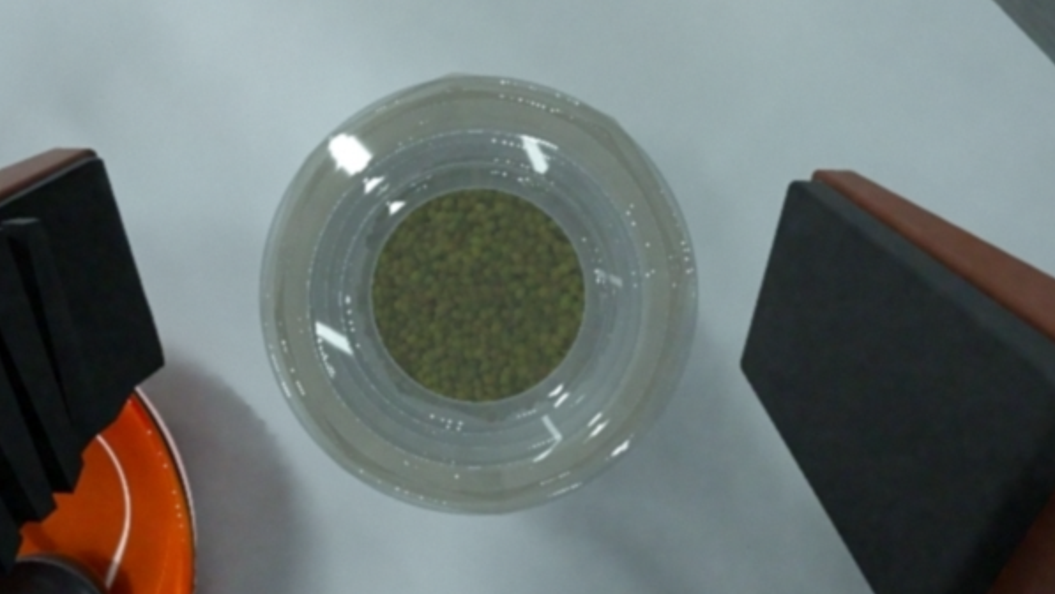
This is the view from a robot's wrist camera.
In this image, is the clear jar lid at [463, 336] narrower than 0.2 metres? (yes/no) yes
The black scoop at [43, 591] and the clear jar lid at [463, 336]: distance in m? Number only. 0.275
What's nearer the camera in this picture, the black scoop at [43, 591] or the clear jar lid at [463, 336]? clear jar lid
